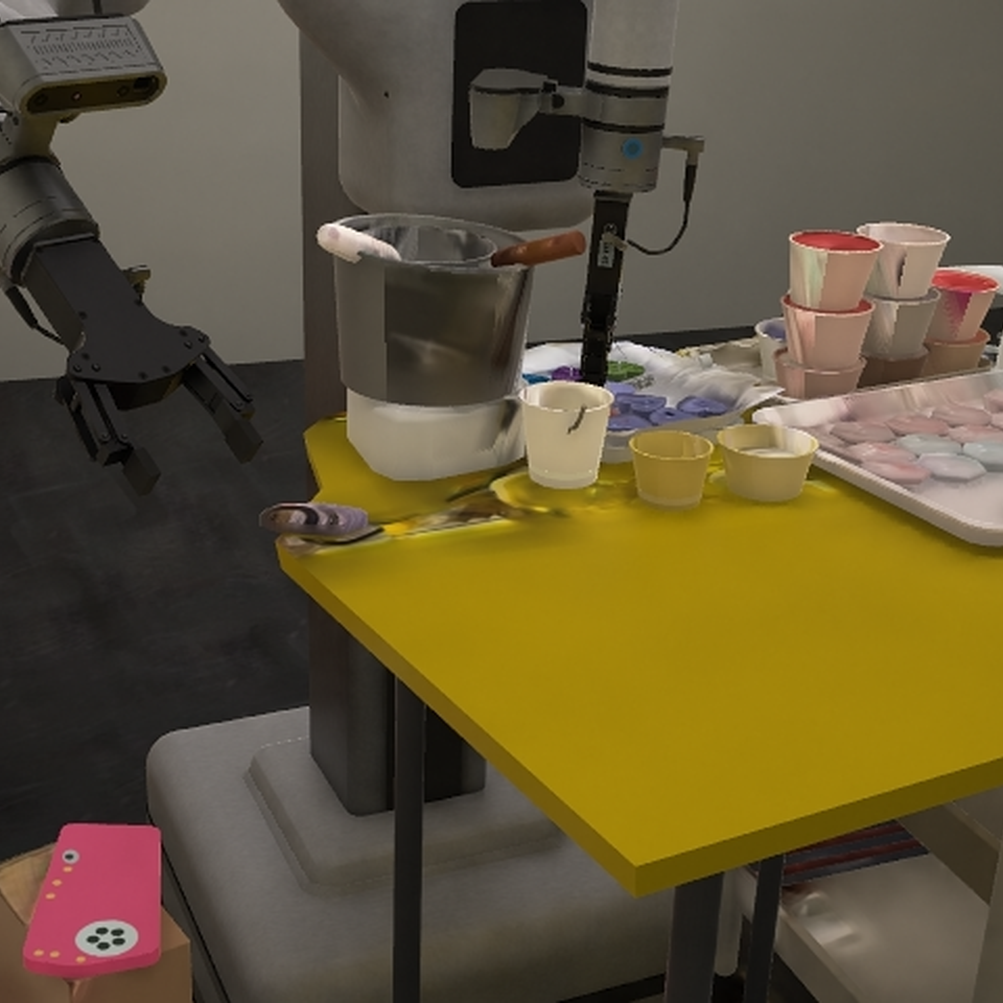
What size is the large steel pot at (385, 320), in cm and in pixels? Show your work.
True span ≈ 13.3 cm
Opposite edges: (338, 324), (526, 339)
Apparent span = √((526 − 338)² + (339 − 324)²) = 189 px
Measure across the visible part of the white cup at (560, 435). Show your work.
True span ≈ 5.5 cm
Opposite edges: (525, 435), (605, 435)
Apparent span = 605 − 525 = 80 px
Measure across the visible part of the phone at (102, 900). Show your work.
True span ≈ 8.1 cm
Opposite edges: (40, 900), (160, 900)
Apparent span = 160 − 40 = 120 px
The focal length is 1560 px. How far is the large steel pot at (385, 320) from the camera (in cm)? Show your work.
Distance from the camera = focal length × true span ÷ apparent span = 1560 × 13.3 ÷ 189 = 109.8 cm
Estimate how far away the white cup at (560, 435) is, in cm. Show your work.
Distance from the camera = focal length × true span ÷ apparent span = 1560 × 5.5 ÷ 80 = 107.2 cm
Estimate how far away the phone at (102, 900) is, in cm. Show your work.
Distance from the camera = focal length × true span ÷ apparent span = 1560 × 8.1 ÷ 120 = 105.3 cm
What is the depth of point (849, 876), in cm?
202.2
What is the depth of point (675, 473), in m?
1.033
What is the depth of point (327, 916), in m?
1.642
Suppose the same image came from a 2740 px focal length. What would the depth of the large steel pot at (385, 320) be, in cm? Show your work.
Distance from the camera = focal length × true span ÷ apparent span = 2740 × 13.3 ÷ 189 = 192.8 cm
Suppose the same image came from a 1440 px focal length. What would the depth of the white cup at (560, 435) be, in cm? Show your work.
Distance from the camera = focal length × true span ÷ apparent span = 1440 × 5.5 ÷ 80 = 99.0 cm
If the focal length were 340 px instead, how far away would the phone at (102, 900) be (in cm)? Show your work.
Distance from the camera = focal length × true span ÷ apparent span = 340 × 8.1 ÷ 120 = 22.9 cm
